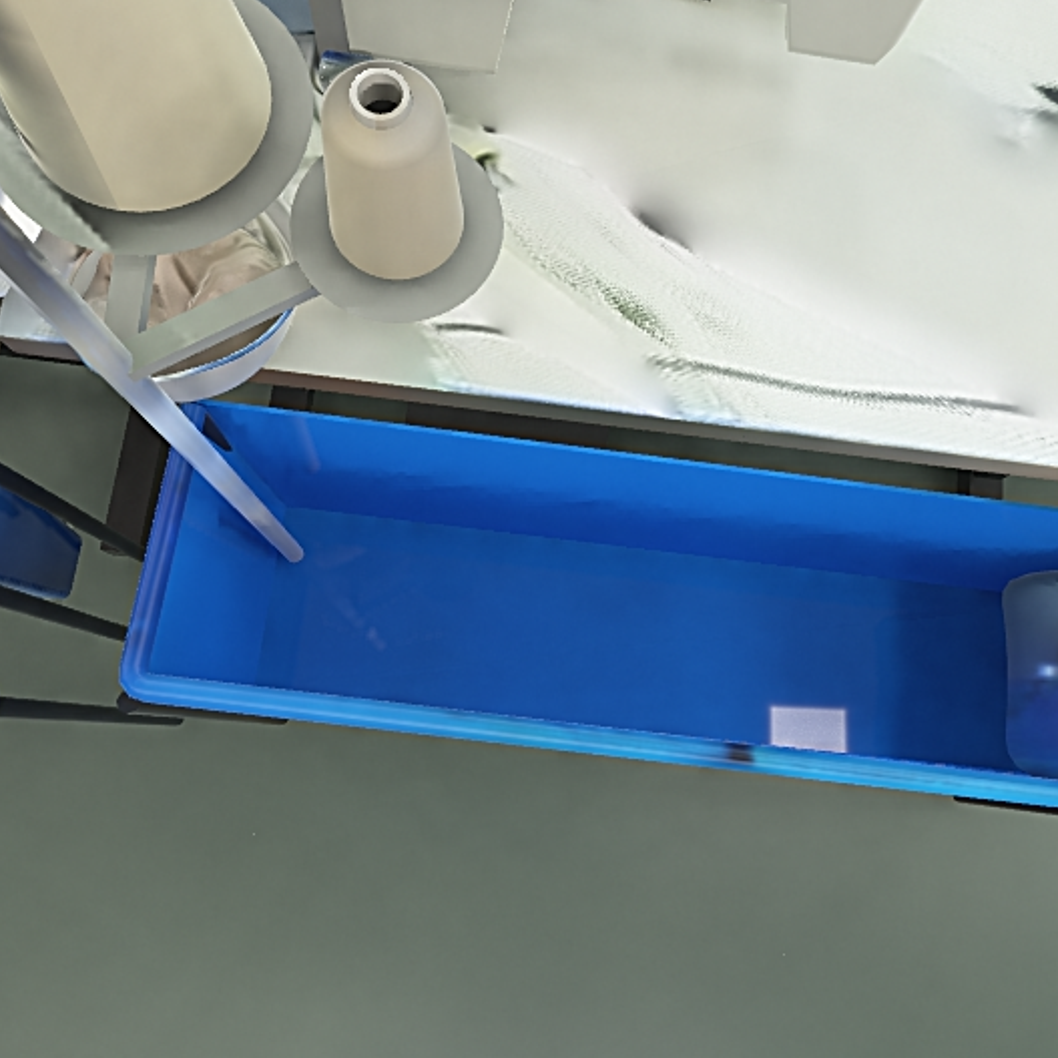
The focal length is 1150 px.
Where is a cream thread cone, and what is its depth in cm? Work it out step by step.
Position in the image: (400, 145)
Endpoints: (325, 176), (455, 163)
Apparent size = √((455 − 325)² + (176 − 163)²) = 131 px
Real size ≈ 6.2 cm
Distance = focal length × real size / apparent size = 1150 × 6.2 / 131 = 54.4 cm
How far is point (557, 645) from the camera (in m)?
1.228
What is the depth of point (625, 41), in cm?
100.9
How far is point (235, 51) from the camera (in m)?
0.573
